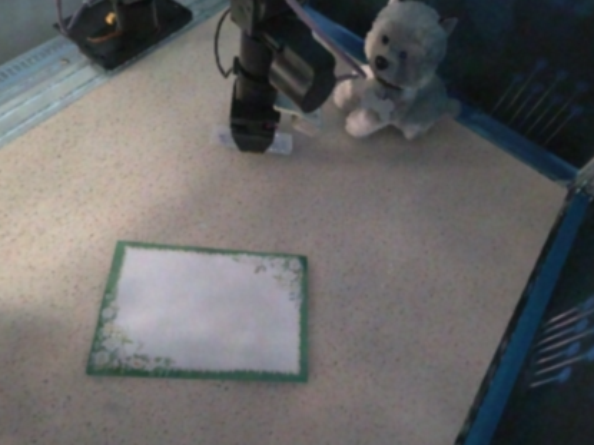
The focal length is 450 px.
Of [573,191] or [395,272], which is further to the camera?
[573,191]

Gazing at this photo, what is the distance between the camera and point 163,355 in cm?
52.3

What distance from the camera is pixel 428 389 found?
55.1 cm

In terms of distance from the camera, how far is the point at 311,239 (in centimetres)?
63.5

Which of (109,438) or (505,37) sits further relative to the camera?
(505,37)

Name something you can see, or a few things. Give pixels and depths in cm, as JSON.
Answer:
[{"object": "white sheet", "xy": [158, 309], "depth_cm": 55.1}]

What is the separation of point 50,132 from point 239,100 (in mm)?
283

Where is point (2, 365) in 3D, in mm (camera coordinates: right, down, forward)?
(-320, 156, 496)

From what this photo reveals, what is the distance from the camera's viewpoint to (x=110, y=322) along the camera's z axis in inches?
21.05

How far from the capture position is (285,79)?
0.515m

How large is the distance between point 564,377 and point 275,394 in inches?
13.00

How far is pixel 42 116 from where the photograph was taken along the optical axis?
26.42 inches

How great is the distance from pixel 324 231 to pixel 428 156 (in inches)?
9.63

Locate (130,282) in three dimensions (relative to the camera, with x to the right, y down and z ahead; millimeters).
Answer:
(-205, 75, 563)

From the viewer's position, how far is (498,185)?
744 mm

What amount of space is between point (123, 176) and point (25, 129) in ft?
0.522

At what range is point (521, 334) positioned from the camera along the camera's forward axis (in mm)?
615
